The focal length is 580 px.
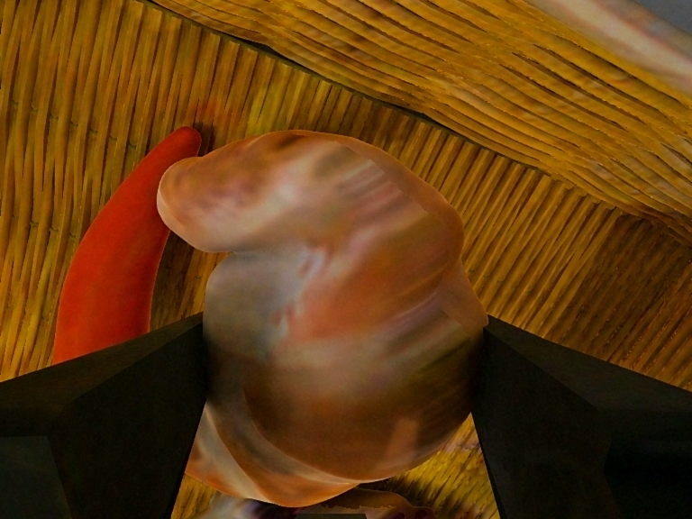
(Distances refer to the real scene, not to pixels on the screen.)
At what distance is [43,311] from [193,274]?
0.184 feet

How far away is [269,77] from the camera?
0.544 ft

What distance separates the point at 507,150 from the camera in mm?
175

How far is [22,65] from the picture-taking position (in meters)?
0.164

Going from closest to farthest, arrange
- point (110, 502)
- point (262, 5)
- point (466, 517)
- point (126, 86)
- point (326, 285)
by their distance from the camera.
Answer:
point (110, 502)
point (326, 285)
point (262, 5)
point (126, 86)
point (466, 517)

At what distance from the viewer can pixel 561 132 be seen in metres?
0.152

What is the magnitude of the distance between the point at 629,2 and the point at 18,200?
175 millimetres

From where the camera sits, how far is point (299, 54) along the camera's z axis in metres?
0.161

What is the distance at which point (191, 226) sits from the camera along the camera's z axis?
0.134 meters

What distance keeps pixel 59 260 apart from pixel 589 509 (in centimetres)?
17.2

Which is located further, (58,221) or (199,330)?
(58,221)

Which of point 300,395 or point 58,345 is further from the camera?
point 58,345

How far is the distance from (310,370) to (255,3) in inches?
3.58

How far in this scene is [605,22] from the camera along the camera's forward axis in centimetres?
10.6

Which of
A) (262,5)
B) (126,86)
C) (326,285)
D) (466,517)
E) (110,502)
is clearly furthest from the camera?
(466,517)

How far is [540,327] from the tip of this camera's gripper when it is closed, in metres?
0.088

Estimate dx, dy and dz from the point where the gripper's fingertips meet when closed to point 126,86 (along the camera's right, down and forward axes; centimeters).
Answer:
(-6.1, -6.5, 0.9)

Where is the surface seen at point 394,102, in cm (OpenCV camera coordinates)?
(1.4, -4.6, 17.1)

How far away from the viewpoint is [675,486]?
0.077 metres

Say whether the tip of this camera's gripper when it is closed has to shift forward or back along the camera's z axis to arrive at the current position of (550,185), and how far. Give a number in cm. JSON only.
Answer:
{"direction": "forward", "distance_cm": 2.5}

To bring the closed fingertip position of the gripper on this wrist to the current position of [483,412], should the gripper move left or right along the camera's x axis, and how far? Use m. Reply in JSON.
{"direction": "right", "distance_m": 0.033}

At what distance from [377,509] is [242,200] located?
0.150m

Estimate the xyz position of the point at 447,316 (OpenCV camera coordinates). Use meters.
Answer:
(0.022, 0.012, 0.127)

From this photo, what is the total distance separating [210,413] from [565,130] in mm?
117

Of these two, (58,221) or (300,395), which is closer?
(300,395)

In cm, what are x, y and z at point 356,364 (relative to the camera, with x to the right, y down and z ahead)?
(0.2, 2.2, 12.1)

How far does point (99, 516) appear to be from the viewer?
0.307ft
